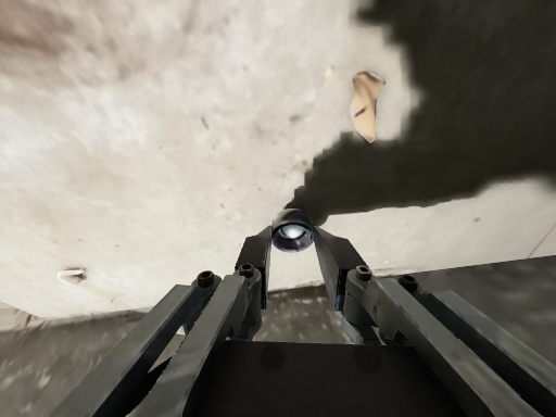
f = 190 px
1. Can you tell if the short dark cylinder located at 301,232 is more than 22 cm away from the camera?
No.
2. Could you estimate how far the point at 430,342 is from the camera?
4 cm.
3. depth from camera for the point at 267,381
4 cm.
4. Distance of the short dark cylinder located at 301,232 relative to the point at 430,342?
11 cm.
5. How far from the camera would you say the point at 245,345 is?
4 cm.
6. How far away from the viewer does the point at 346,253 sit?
8 cm.
